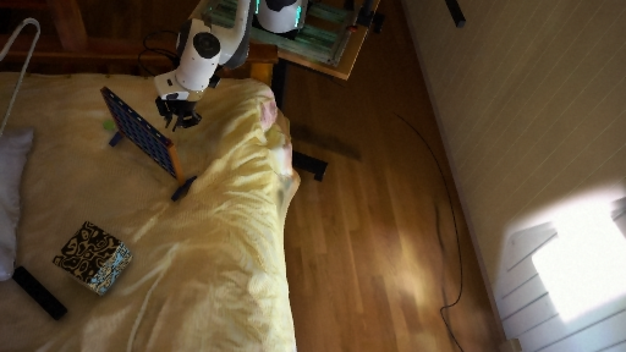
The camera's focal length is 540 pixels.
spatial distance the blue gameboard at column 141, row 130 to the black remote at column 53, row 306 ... 0.5 meters
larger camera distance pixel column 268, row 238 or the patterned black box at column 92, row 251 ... pixel column 268, row 238
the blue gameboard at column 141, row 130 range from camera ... 1.4 meters
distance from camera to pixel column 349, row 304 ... 2.3 meters
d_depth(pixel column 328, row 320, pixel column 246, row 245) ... 0.8 meters
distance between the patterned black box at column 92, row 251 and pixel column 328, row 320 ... 1.2 meters
